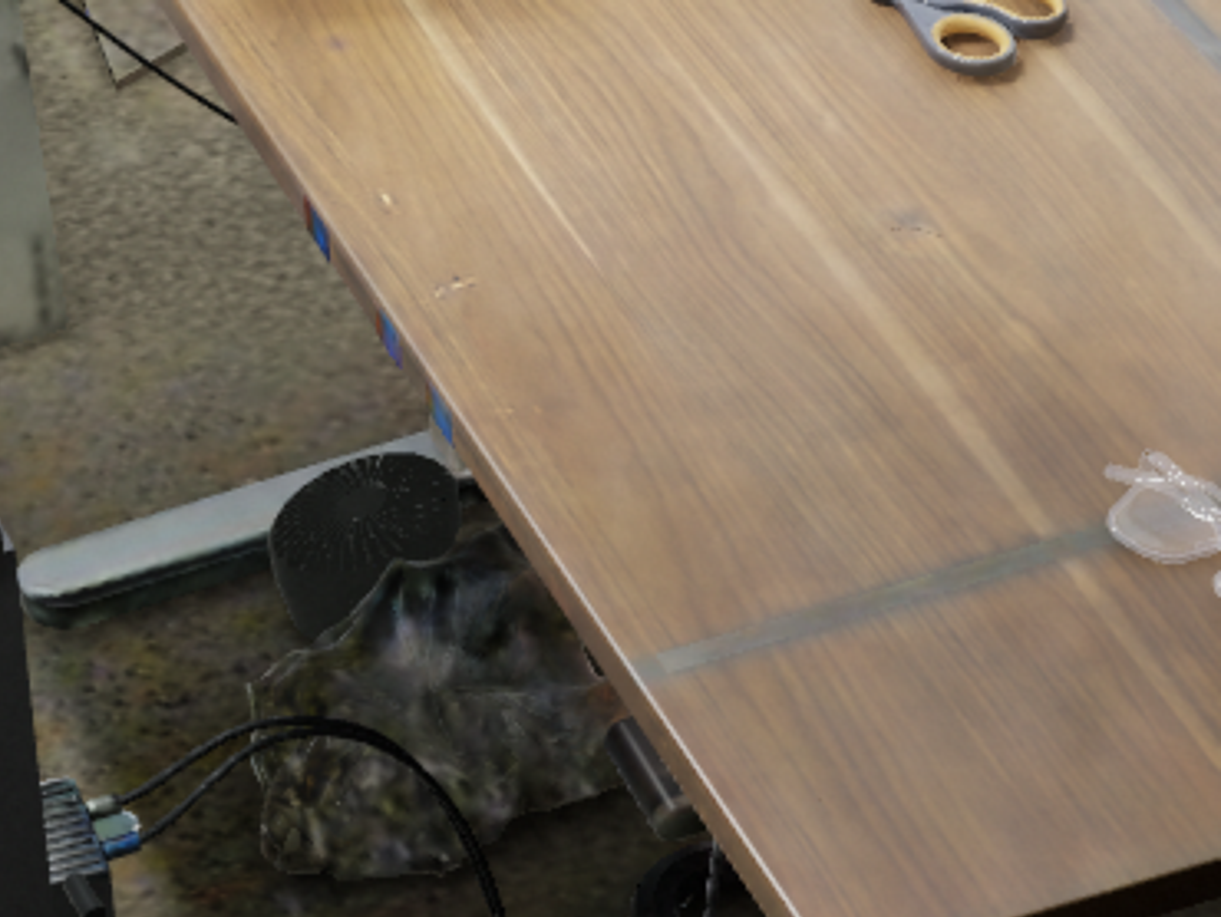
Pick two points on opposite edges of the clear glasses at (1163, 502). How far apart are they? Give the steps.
Real size ≈ 5.4 cm
Edge pixels: (1163, 455), (1163, 564)
Size in pixels = 564 − 455 = 109 px
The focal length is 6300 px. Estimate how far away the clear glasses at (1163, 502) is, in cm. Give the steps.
Depth = focal length × real size / size in pixels = 6300 × 5.4 / 109 = 312.1 cm
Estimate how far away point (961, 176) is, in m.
3.198
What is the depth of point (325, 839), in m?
4.088
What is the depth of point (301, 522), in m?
4.284
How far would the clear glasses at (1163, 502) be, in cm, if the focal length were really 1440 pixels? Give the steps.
Depth = focal length × real size / size in pixels = 1440 × 5.4 / 109 = 71.3 cm
